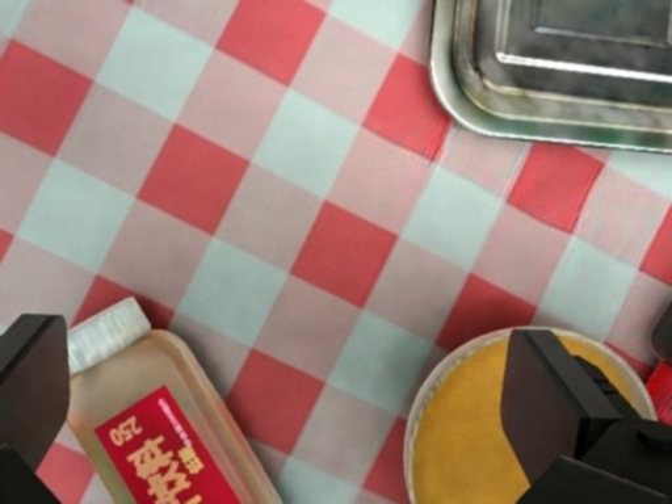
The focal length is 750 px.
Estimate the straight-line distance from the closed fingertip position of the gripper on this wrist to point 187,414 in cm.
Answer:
18.9

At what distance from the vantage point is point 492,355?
33.5 cm

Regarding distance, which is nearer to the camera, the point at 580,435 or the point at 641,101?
the point at 580,435

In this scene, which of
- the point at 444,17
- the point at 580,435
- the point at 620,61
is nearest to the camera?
the point at 580,435

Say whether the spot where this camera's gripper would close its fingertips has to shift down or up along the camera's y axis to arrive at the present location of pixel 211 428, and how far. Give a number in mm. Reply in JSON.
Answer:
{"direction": "down", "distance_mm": 57}

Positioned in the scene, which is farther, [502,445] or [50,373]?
[502,445]

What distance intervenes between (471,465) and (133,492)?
150 millimetres

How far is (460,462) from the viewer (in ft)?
1.101

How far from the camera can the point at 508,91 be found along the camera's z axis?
368 millimetres

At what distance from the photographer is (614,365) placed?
338 mm

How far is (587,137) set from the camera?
36.1 cm

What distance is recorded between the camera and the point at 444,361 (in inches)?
13.13

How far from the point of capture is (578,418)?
11.1 cm

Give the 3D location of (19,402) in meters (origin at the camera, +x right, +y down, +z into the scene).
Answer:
(-0.050, 0.024, 0.118)

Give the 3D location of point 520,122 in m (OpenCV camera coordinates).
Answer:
(0.088, -0.062, 0.355)

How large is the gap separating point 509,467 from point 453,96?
17.3 cm

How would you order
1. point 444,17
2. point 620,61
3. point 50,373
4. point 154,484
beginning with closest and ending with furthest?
point 50,373, point 154,484, point 444,17, point 620,61

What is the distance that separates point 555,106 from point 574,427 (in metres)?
0.281

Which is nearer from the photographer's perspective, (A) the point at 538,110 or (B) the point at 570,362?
(B) the point at 570,362

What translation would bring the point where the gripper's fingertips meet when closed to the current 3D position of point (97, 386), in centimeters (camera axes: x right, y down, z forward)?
(-9.3, 3.7, 16.7)

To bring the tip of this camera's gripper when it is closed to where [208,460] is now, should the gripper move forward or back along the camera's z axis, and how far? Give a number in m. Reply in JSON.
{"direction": "forward", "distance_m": 0.175}

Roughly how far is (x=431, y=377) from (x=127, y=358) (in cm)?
13.2

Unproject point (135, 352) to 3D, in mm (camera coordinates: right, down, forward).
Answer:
(-86, 43, 321)

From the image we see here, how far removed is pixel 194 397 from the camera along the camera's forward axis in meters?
0.325

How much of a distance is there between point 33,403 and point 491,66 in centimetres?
29.8

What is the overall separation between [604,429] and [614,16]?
1.038ft

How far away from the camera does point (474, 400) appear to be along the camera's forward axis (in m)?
0.335
